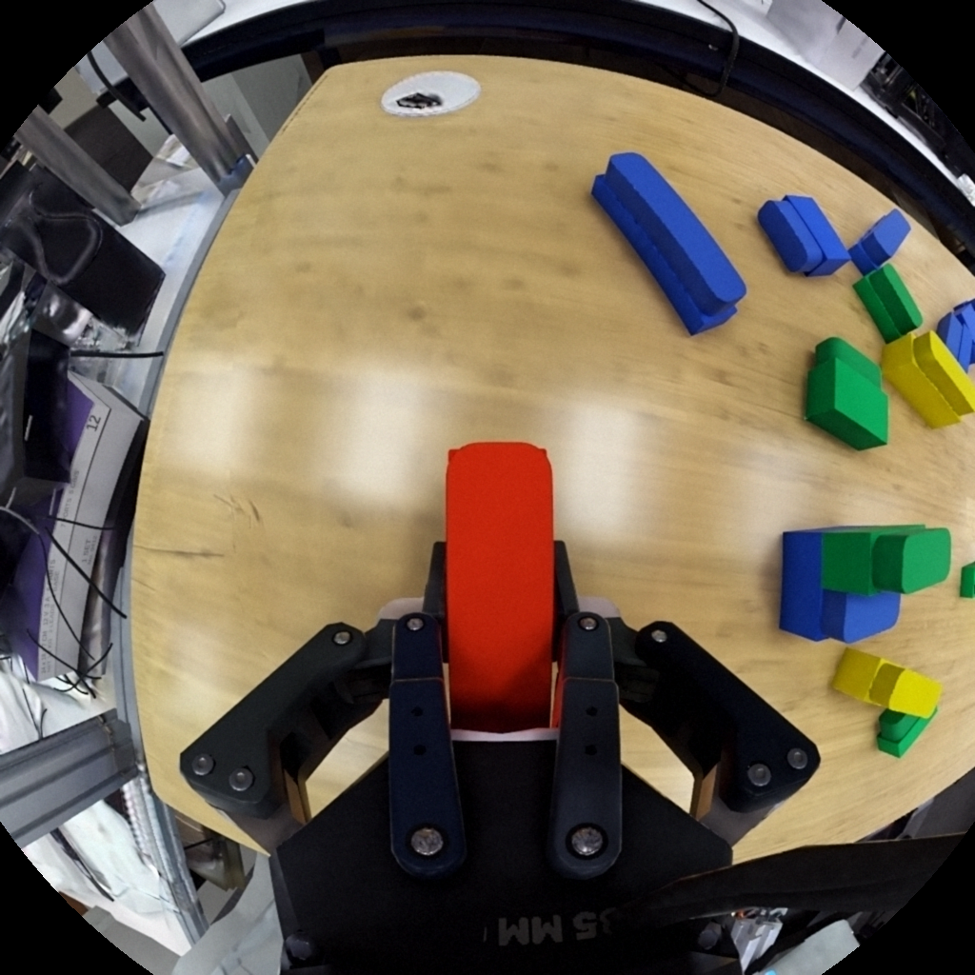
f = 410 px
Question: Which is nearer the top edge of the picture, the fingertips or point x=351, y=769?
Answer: The fingertips.

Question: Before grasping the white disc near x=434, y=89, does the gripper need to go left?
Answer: Yes.

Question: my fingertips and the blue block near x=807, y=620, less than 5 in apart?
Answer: No.

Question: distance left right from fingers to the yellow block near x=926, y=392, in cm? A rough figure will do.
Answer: 36 cm right.

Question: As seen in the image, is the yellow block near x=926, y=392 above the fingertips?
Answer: Yes.

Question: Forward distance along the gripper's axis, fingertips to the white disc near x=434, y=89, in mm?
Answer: 248 mm.

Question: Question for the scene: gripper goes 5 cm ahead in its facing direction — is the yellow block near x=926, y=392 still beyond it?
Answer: Yes.

